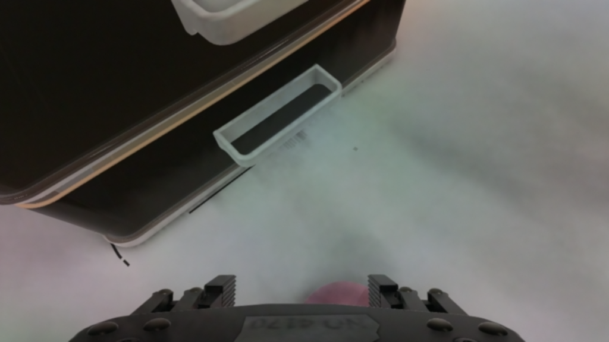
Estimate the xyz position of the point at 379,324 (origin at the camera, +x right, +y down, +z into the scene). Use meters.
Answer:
(0.016, 0.033, 0.062)

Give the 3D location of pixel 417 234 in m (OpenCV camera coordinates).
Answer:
(0.090, 0.051, 0.228)

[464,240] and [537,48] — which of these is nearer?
[464,240]

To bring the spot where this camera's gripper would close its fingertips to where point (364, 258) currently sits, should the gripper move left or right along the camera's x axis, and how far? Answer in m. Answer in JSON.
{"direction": "right", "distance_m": 0.048}

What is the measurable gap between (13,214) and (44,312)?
99mm

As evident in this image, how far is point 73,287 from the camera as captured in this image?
0.22m

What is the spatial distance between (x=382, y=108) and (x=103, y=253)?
281 millimetres

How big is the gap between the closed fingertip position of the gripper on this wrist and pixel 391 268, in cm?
11.6

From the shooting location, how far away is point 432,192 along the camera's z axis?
24.4cm

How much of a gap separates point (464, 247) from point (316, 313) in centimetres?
19.6

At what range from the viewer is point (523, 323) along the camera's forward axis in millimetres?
196

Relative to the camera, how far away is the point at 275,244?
22.9cm

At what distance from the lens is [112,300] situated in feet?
0.70

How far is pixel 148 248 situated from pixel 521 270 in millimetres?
289

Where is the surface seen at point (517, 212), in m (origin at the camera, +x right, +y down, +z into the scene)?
(0.173, 0.034, 0.233)

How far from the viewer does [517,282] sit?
0.21 meters

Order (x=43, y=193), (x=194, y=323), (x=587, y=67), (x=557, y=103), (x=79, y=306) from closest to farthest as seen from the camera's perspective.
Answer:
(x=194, y=323) < (x=43, y=193) < (x=79, y=306) < (x=557, y=103) < (x=587, y=67)

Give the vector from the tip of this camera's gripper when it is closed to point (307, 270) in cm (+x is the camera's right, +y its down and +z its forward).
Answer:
(0.4, 2.1, 9.5)

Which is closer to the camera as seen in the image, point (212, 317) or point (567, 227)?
point (212, 317)

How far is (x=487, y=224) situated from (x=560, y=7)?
12.56 inches

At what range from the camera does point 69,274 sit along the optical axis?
8.87 inches

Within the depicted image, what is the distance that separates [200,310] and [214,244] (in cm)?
16.8

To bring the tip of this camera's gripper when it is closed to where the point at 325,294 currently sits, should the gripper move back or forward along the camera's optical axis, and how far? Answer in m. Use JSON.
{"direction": "forward", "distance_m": 0.045}

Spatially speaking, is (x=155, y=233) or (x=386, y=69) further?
(x=386, y=69)

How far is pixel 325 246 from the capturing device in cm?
22.7

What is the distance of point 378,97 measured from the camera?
0.30m

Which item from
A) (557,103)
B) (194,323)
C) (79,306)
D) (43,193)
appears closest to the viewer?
(194,323)
